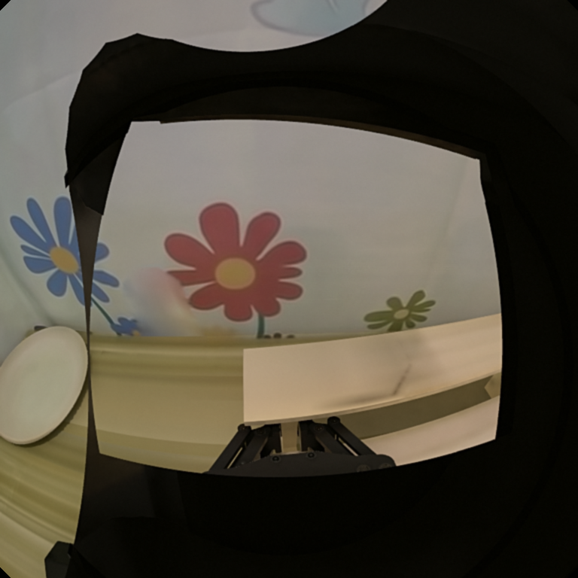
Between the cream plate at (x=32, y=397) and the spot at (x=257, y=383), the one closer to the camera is the spot at (x=257, y=383).
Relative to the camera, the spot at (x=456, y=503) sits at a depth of one centimetre.
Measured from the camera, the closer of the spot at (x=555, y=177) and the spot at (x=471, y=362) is the spot at (x=555, y=177).
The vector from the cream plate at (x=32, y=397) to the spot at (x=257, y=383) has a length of thirty-eight centimetres.
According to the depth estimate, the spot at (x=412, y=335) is eighteen centimetres from the camera.
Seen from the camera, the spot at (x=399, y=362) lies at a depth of sixteen centimetres.
